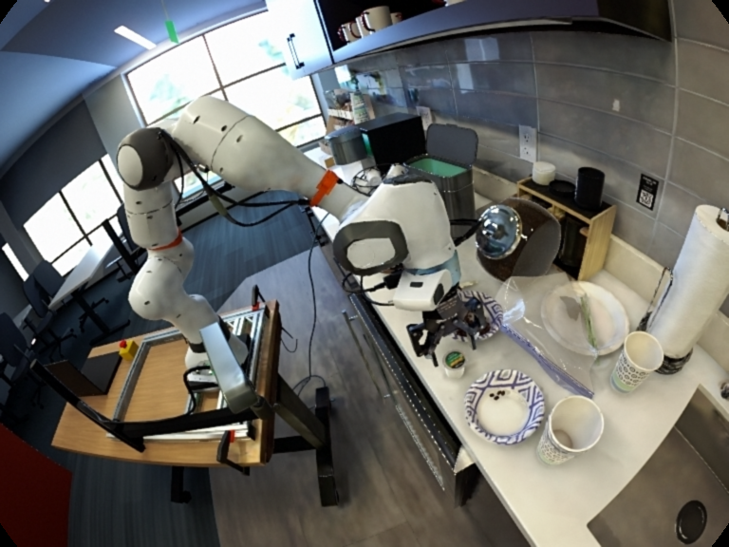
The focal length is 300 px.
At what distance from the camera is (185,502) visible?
1.109 metres

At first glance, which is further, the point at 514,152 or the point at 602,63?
the point at 514,152

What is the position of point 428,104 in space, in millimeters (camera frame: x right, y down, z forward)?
(280, -737, 1173)

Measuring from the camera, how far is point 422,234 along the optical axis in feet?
1.350

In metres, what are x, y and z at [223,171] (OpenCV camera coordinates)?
(-0.204, -0.148, 0.392)

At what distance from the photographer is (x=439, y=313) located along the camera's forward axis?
0.481m

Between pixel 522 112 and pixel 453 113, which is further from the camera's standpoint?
pixel 453 113

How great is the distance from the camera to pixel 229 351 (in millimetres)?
331

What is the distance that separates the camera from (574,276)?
66.8 cm

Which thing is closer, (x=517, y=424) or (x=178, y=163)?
(x=178, y=163)

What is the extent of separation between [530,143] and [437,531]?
4.793ft

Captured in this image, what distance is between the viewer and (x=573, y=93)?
0.533m

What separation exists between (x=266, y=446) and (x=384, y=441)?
79.7 centimetres

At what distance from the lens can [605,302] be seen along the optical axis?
0.584 metres

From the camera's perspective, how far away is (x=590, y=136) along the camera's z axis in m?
0.553

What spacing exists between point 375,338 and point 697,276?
2.442 ft

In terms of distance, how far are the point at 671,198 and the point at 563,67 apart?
40.1 cm
